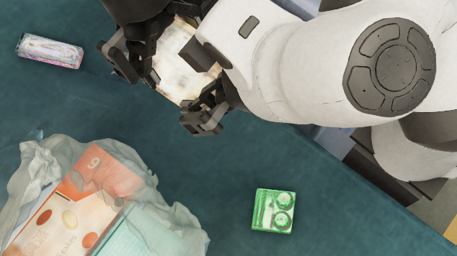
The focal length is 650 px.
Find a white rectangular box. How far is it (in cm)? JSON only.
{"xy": [65, 54], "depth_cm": 106.8}
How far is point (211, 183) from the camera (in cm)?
105.6
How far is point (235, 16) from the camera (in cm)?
55.1
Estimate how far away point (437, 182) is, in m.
1.075
